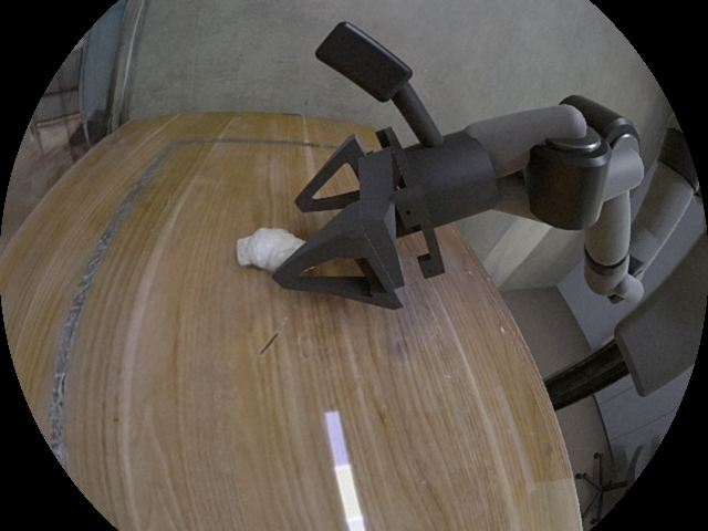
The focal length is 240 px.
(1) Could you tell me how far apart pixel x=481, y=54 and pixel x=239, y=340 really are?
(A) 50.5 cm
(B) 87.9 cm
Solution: (B) 87.9 cm
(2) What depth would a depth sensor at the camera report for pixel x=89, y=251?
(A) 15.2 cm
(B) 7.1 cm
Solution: (A) 15.2 cm
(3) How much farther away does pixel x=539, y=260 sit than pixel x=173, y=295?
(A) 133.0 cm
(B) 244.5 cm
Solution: (A) 133.0 cm
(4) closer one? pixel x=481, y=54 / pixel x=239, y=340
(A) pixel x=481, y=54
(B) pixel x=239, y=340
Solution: (B) pixel x=239, y=340
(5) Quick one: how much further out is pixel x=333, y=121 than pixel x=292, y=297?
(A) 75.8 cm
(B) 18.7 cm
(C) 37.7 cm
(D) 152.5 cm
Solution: (C) 37.7 cm
